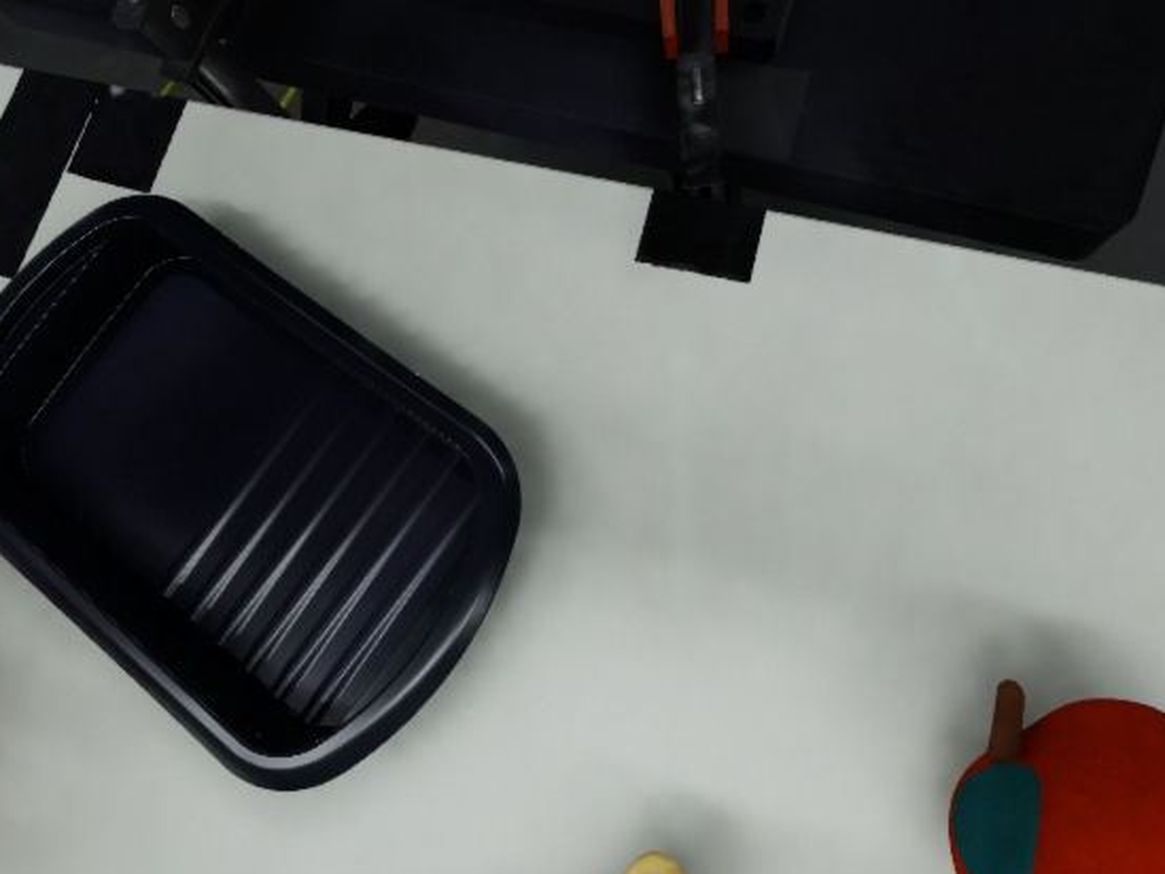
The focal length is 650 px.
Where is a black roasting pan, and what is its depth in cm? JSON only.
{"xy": [302, 446], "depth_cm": 27.6}
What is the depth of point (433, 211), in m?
0.290
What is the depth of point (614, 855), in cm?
23.8
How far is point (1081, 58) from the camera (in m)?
0.268
